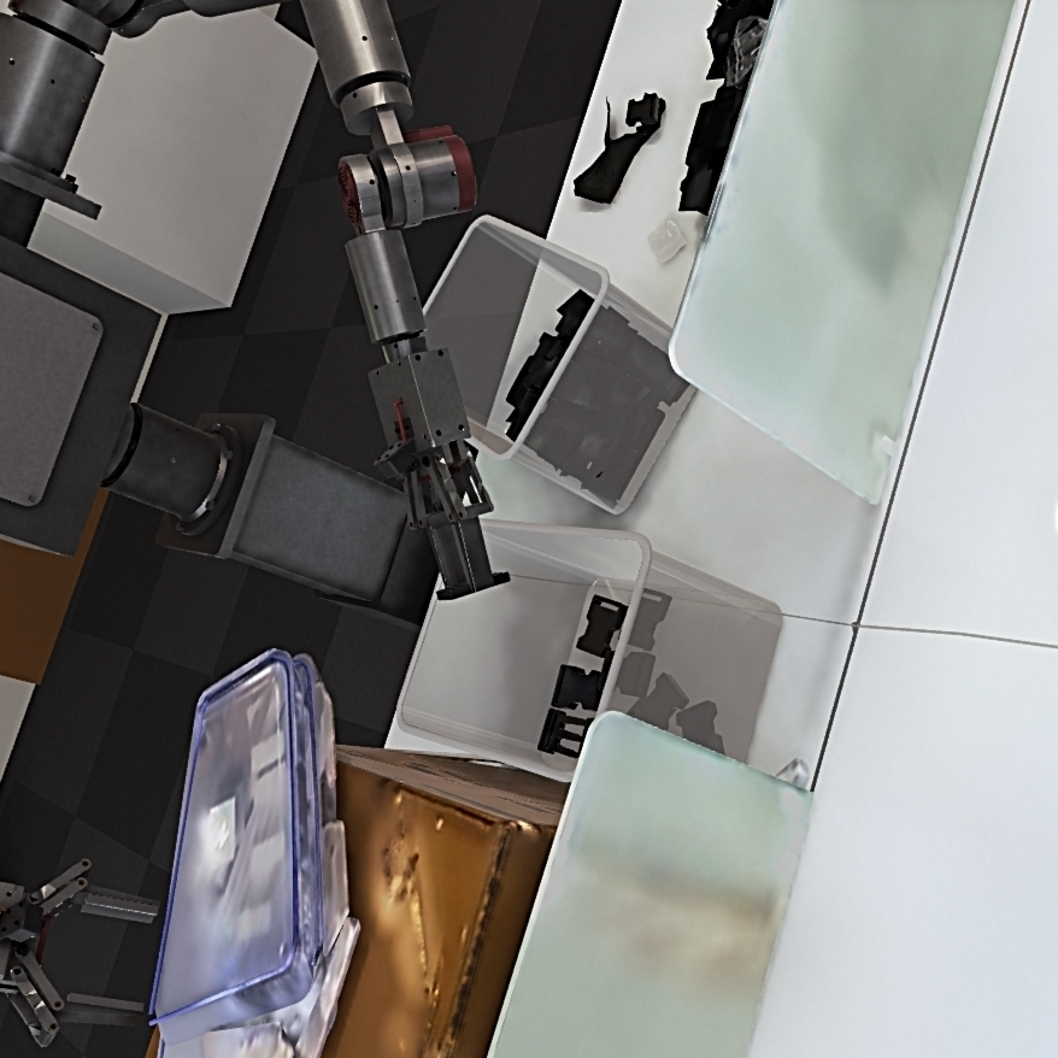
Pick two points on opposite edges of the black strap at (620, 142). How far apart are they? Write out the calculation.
True size ~ 12.5 cm
Edges: (597, 202), (637, 101)
Size in the image = sqrt((637 - 597)**2 + (202 - 101)**2) = 109 px
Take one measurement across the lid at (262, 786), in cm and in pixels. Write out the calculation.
True size ~ 30.0 cm
Edges: (226, 1026), (284, 650)
Size in the image = sqrt((284 - 226)**2 + (1026 - 650)**2) = 380 px
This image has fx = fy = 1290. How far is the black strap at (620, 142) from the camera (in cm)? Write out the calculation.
Depth = focal length * true size / size in the image = 1290 * 12.5 / 109 = 147.9 cm
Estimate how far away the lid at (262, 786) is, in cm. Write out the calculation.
Depth = focal length * true size / size in the image = 1290 * 30.0 / 380 = 101.8 cm
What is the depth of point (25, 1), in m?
1.241
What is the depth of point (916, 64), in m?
1.126
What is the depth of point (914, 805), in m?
1.041
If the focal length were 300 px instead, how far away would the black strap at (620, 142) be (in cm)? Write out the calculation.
Depth = focal length * true size / size in the image = 300 * 12.5 / 109 = 34.4 cm
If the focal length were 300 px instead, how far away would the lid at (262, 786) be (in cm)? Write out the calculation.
Depth = focal length * true size / size in the image = 300 * 30.0 / 380 = 23.7 cm
